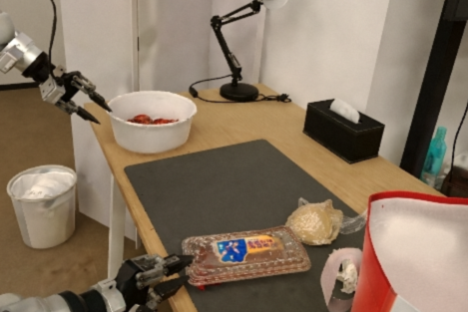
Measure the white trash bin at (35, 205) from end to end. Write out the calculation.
True size: about 34.7 cm
Edge pixels: (41, 165), (41, 248)
Size in pixels = 248 - 165 = 83 px
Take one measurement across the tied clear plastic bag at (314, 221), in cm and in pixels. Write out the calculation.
True size: about 15.8 cm
Edge pixels: (287, 220), (364, 225)
Size in pixels = sqrt((364 - 287)^2 + (225 - 220)^2) = 77 px
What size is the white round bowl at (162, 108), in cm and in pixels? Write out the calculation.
True size: about 20.3 cm
Edge pixels: (110, 122), (191, 122)
Size in pixels = 191 - 110 = 81 px
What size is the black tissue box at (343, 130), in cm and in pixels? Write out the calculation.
True size: about 23.1 cm
Edge pixels: (306, 109), (379, 151)
Size in pixels = sqrt((379 - 306)^2 + (151 - 109)^2) = 84 px
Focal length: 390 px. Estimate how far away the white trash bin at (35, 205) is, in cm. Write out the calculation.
Depth = focal length * true size / size in pixels = 390 * 34.7 / 83 = 163.0 cm
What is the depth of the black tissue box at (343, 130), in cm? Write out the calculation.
Depth = focal length * true size / size in pixels = 390 * 23.1 / 84 = 107.2 cm
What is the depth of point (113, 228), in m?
1.376
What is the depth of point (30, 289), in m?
1.442
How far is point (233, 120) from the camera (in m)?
1.220
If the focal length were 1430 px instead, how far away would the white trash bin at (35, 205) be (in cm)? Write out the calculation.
Depth = focal length * true size / size in pixels = 1430 * 34.7 / 83 = 597.8 cm
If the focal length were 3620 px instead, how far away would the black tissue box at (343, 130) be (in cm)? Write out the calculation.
Depth = focal length * true size / size in pixels = 3620 * 23.1 / 84 = 995.5 cm
